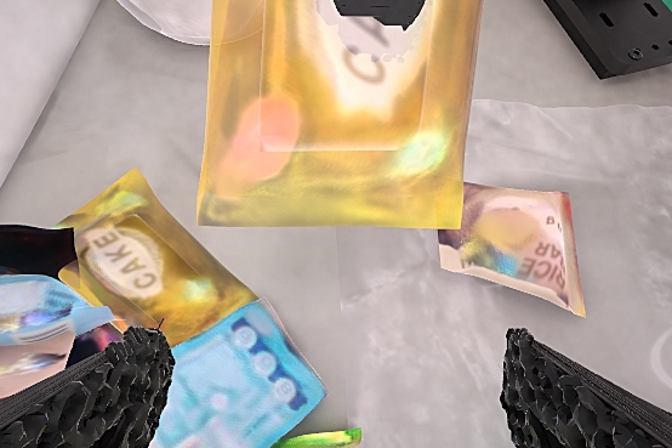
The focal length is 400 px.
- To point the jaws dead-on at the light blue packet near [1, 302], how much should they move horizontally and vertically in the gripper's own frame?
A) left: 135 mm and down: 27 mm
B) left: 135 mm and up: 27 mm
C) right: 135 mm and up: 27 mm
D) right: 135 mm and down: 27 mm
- A
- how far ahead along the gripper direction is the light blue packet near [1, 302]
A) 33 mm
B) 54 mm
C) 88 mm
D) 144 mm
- B
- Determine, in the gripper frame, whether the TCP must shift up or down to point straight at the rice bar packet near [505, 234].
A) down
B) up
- A
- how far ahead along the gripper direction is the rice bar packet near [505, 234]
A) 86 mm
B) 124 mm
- B
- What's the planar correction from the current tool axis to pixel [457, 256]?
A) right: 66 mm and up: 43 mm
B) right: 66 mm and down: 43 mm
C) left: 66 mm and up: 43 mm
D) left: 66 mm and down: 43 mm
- B
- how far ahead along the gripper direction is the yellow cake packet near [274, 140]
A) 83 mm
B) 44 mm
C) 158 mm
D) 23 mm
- D
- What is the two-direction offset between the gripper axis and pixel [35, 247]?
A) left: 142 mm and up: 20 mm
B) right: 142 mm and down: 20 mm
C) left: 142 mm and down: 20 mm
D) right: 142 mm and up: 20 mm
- C
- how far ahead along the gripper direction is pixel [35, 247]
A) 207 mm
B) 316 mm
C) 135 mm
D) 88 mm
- D
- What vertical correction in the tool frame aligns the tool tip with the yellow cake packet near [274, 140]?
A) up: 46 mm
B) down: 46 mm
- A
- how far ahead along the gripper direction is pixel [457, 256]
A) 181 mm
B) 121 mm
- B
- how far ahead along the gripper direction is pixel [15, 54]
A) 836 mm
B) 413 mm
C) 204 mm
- C
